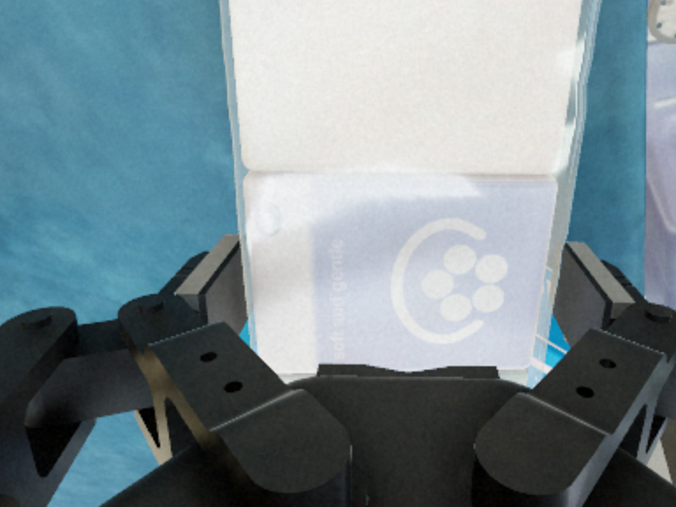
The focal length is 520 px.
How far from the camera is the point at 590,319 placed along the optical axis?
11.5cm

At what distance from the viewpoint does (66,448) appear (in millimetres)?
105

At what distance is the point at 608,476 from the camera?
6.6 centimetres

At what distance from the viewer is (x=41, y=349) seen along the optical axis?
0.10 metres

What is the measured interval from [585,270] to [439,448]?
0.229 ft

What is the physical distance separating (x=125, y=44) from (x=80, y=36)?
1.8 centimetres

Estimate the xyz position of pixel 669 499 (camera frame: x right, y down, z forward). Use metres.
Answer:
(0.042, 0.031, 0.062)

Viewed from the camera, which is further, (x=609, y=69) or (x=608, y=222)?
(x=608, y=222)

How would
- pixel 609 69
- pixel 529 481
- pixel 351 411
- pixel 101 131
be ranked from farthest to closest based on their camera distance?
1. pixel 101 131
2. pixel 609 69
3. pixel 351 411
4. pixel 529 481

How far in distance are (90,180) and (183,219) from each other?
4.6 centimetres

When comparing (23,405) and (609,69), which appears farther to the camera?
(609,69)

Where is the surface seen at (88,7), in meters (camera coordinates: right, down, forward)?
(-0.092, -0.093, 0.203)

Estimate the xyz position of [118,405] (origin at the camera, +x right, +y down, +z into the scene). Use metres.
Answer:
(-0.041, 0.029, 0.110)

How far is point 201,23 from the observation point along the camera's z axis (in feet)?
0.65

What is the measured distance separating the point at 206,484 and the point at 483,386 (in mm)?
42

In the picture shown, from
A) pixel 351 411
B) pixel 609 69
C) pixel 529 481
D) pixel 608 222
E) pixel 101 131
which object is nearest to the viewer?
pixel 529 481

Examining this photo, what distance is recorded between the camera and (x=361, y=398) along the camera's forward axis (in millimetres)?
83

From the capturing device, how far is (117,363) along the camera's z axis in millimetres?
107

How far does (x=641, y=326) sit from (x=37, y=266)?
0.32 meters

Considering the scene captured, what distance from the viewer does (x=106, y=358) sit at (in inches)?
4.17

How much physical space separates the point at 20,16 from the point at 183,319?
176mm

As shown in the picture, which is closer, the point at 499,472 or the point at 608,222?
the point at 499,472

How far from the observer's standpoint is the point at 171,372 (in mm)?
82
